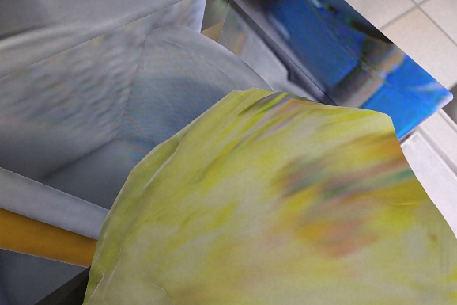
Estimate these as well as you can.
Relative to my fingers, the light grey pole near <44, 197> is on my left.
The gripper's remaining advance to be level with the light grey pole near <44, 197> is 10.6 cm.
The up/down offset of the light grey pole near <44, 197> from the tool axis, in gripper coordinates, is 3.1 cm down.
